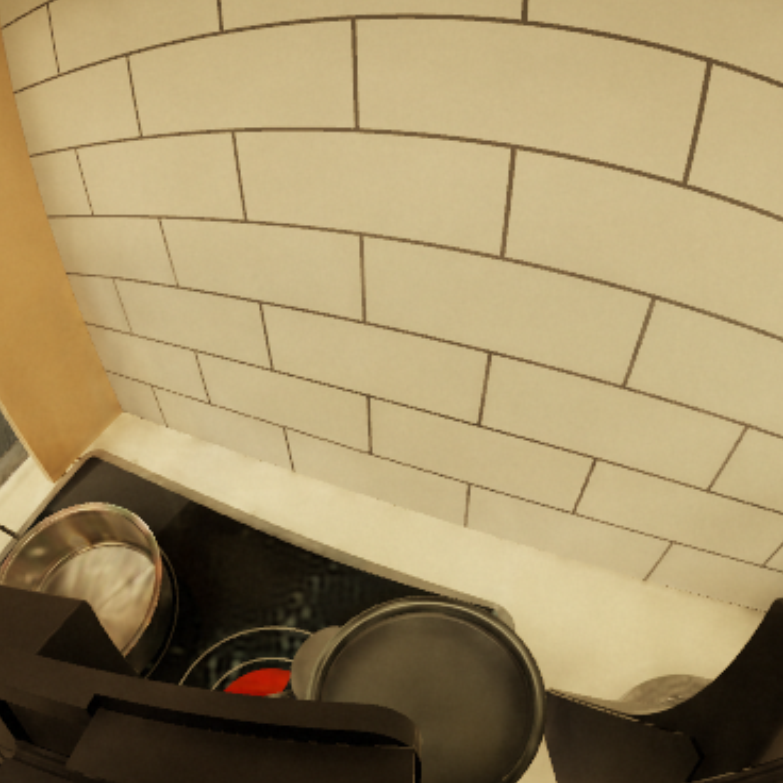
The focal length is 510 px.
How far to the side of the end effector does the point at (x=473, y=350) lie, in centimetres? Answer in JSON. Positive means right.
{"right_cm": 1.6}
How far to the side of the end effector does the point at (x=647, y=569) lie, in centimetres? Answer in JSON. Use signs: + is right.
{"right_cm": 11.1}
Teleop check — nudging the hand 4 centimetres forward, would it still be short of the point at (x=473, y=350)? Answer in JSON.
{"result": true}
